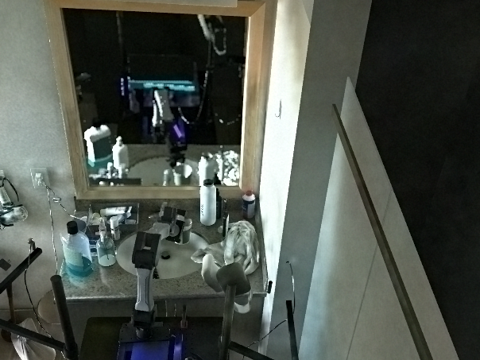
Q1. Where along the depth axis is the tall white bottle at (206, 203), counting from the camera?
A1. 2.75m

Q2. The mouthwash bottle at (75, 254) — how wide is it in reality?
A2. 0.11m

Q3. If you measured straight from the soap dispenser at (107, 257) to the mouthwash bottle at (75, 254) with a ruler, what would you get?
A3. 0.15m

